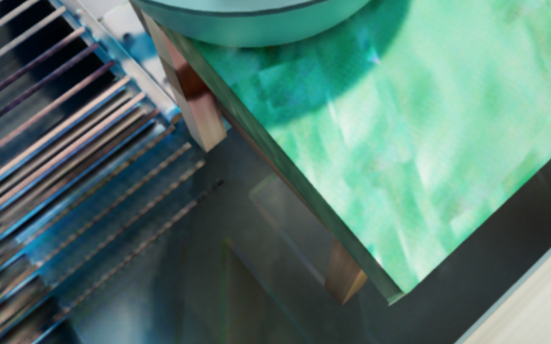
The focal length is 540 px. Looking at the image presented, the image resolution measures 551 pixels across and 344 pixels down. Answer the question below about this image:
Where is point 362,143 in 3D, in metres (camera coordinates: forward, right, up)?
(0.339, 0.055, 0.018)

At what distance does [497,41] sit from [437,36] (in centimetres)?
3.9

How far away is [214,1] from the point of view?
293 mm

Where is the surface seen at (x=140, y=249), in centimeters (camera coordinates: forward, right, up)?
(93.6, -23.2, -13.5)

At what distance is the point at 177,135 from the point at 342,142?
0.710 m

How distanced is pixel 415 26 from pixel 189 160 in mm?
689

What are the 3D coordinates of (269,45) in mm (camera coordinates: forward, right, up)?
(360, -4, 84)

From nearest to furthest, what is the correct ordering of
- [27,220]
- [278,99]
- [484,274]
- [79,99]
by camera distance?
[278,99], [484,274], [27,220], [79,99]

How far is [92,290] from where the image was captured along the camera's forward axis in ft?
3.022

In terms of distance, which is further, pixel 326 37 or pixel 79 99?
pixel 79 99

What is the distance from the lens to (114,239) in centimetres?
96.4

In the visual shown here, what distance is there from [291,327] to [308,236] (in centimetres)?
15.7

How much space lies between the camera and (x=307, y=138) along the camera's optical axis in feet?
1.122

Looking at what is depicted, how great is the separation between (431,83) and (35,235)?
81.2cm

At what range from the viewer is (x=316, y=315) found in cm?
91.0

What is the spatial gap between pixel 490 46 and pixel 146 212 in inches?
29.22

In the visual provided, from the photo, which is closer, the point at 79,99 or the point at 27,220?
the point at 27,220

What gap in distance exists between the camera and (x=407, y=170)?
1.087ft

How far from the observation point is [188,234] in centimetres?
96.0

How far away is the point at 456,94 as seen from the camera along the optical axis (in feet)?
1.129

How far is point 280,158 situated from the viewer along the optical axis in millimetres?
363

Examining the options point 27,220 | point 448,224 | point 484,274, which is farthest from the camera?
point 27,220

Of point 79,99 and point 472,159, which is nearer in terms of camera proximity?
point 472,159
